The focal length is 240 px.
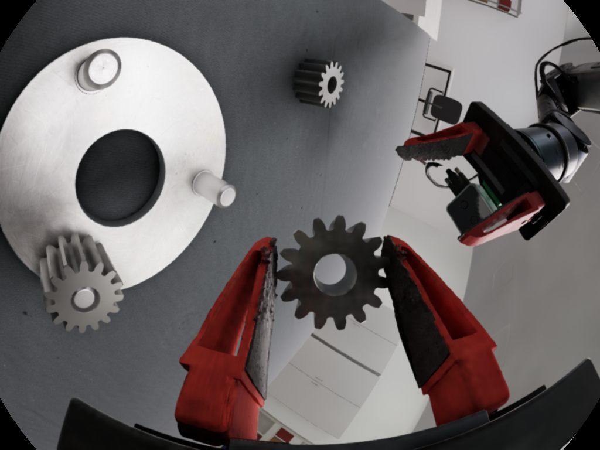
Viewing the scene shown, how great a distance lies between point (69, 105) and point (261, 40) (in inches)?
4.85

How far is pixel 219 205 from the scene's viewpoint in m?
0.13

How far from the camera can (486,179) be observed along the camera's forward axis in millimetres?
153

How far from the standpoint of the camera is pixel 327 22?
0.527 feet

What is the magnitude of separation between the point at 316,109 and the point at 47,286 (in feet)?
0.80

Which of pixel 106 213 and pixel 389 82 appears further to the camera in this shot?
pixel 389 82

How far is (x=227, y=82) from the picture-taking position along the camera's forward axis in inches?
4.92

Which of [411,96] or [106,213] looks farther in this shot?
[411,96]

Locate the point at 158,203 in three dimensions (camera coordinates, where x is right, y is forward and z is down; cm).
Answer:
(-8.0, 11.8, -1.2)

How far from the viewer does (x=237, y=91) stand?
0.14 metres

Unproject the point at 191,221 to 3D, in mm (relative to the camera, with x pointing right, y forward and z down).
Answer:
(-71, 145, -2)

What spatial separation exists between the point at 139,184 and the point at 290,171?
148 mm

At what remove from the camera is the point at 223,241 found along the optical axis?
194mm

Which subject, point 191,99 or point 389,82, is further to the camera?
point 389,82

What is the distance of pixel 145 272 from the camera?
127mm

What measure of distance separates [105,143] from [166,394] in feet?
0.92

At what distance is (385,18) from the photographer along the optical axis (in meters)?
0.23
